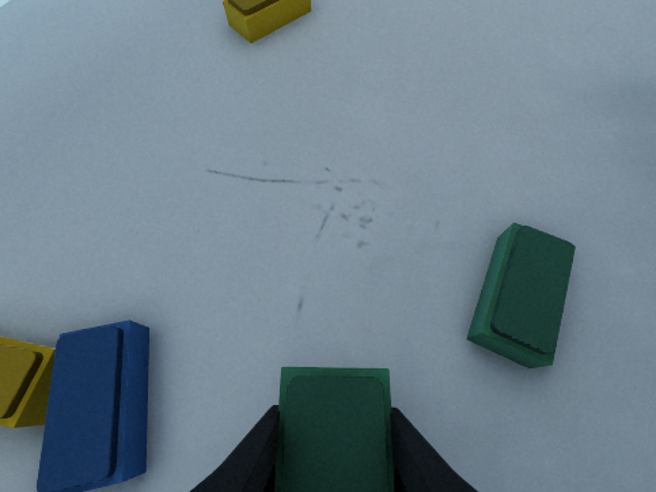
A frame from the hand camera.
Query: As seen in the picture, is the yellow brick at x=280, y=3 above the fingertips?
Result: yes
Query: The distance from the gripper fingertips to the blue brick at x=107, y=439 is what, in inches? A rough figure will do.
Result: 4 inches
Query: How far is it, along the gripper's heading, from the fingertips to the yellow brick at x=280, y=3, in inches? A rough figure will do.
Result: 9 inches
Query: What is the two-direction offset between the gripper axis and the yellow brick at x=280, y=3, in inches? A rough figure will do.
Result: 2 inches to the left, then 7 inches up
